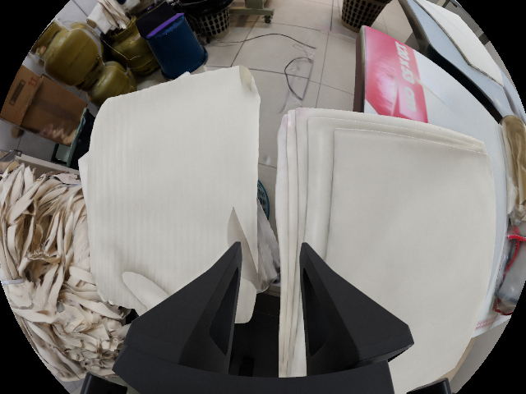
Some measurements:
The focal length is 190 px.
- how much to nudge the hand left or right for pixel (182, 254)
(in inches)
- 5.6 in to the left
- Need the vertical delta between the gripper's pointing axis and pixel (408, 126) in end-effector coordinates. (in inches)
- 2.7 in up
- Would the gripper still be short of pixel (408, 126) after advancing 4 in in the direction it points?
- yes
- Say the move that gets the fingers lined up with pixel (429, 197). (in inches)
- 7.3 in to the right, 0.1 in up
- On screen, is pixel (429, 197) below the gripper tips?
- no
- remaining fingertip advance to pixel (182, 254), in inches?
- 4.6 in
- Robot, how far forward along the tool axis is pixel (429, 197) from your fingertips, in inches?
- 2.6 in
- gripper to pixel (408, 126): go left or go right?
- right
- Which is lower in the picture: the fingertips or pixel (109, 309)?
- pixel (109, 309)
